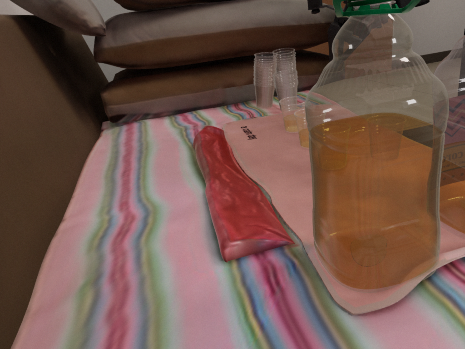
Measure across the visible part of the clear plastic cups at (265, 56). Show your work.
Actual span ≈ 6.0 cm
Opposite edges: (255, 56), (276, 56)
Span in the image = 276 - 255 = 21 px
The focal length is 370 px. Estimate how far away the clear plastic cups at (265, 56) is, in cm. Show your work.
Distance = focal length × actual span / span in the image = 370 × 6.0 / 21 = 105.7 cm
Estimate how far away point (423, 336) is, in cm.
32.7
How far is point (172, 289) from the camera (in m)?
0.422
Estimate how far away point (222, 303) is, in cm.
40.2
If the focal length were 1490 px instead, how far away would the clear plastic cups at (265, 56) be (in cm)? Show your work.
Distance = focal length × actual span / span in the image = 1490 × 6.0 / 21 = 425.7 cm
